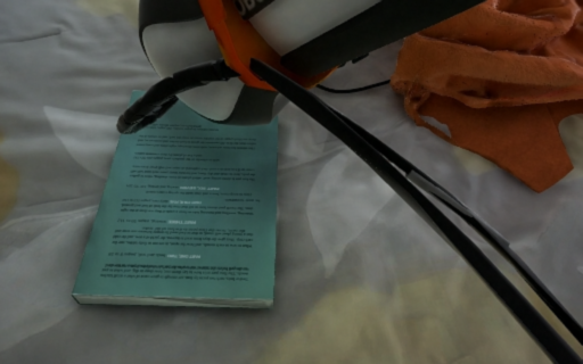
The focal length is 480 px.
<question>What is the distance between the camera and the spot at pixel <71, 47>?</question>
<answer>23.6in</answer>
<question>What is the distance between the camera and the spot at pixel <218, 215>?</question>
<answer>16.9in</answer>
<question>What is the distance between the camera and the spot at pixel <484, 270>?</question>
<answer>5.3in</answer>
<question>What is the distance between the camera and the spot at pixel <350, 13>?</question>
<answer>6.0in</answer>
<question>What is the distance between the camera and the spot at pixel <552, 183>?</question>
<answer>19.8in</answer>
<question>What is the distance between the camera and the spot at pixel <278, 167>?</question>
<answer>19.5in</answer>
